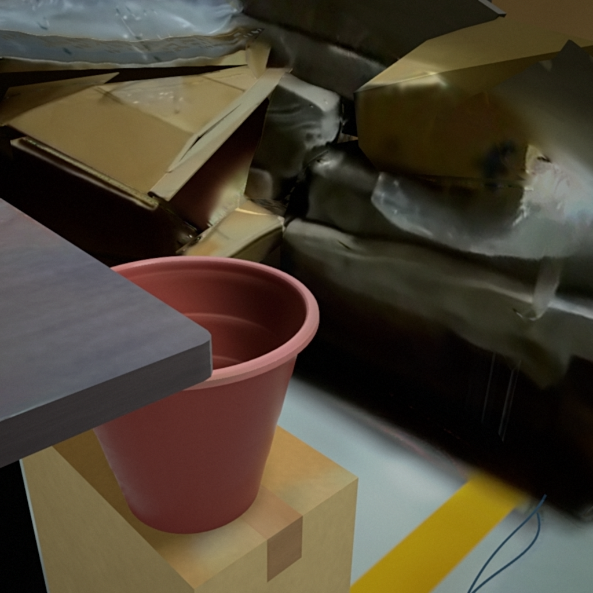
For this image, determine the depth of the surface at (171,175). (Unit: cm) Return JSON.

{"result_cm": 125.6}

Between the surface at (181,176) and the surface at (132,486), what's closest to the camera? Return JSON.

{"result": "surface at (132,486)"}

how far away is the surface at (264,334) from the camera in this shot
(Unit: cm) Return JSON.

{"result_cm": 71.5}

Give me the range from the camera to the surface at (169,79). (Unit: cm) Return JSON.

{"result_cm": 152.6}

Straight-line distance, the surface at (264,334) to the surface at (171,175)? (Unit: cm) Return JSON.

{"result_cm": 64.4}

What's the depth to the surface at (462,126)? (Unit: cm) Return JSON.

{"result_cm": 110.6}

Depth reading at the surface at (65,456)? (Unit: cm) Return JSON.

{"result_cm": 75.4}

